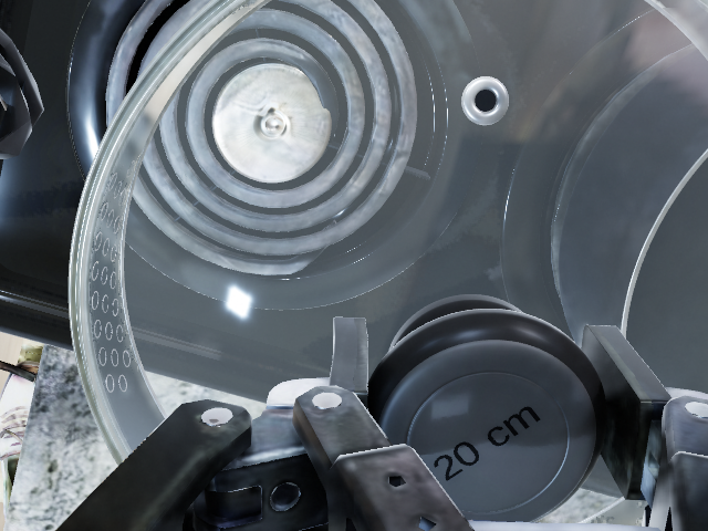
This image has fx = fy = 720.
Q1. Compute the depth of the stove burner coil seen at (132,40) in camera coordinates. Round it. Answer in a sentence.
A1. The stove burner coil seen at (132,40) has a depth from the camera of 31 centimeters.

Q2. Could you estimate how far the spot at pixel (420,501) is from the camera? Round it. Answer in a sentence.
A2. The spot at pixel (420,501) has a depth from the camera of 9 centimeters.

Q3. Of the two, the spot at pixel (570,454) and the spot at pixel (69,476), which one is farther back? Answer in a sentence.
A3. Given the spot at pixel (570,454) and the spot at pixel (69,476), the farther one from the lens is the spot at pixel (69,476).

